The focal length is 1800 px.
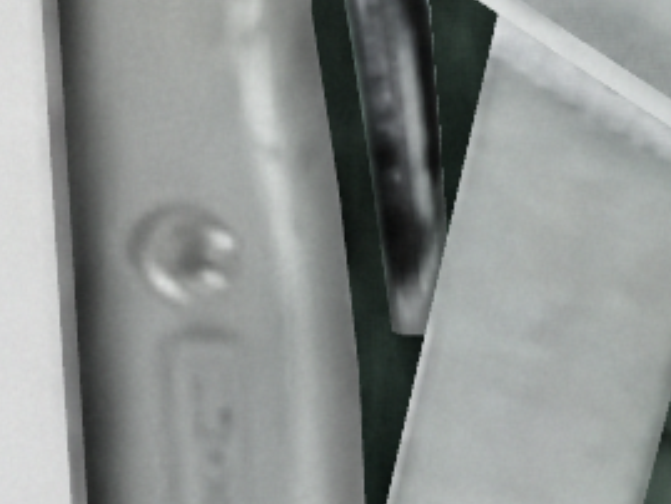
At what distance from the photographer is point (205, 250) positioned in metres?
0.219

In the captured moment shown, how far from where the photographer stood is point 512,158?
0.726ft

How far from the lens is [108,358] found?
0.223m

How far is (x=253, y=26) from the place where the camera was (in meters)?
0.216

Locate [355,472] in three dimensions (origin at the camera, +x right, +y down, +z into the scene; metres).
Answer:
(0.002, 0.027, 0.227)

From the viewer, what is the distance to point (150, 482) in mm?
225

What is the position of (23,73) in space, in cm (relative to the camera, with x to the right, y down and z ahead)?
(-3.7, -2.1, 21.2)

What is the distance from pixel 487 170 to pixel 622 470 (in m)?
0.041

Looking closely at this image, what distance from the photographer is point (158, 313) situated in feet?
0.723

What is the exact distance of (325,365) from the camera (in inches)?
8.80

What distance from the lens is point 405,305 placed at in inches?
9.03

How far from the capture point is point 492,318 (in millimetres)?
225

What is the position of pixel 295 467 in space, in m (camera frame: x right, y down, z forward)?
(-0.005, 0.027, 0.225)
